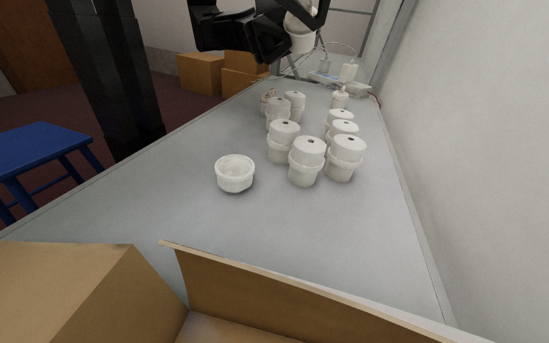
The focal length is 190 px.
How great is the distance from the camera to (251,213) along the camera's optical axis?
0.766 feet

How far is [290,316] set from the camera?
13.4 centimetres

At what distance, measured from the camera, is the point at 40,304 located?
0.100 meters

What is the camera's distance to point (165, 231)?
20.4cm

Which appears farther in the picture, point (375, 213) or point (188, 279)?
point (375, 213)

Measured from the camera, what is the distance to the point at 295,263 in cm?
19.3

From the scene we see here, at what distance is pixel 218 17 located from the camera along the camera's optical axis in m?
0.461

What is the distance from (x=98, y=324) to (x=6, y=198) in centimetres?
164.0

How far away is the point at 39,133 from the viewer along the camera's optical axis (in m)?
0.780

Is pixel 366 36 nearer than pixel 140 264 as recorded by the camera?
No

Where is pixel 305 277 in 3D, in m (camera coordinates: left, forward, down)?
(-0.029, 0.184, 0.097)

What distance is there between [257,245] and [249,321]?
65 millimetres

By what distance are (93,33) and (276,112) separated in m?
0.427

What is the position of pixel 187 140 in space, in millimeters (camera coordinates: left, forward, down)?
(150, 338, -55)

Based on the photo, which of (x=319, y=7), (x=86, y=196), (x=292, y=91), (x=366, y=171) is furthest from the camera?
(x=292, y=91)

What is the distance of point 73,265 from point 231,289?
9.3cm

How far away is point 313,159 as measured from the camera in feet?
0.797
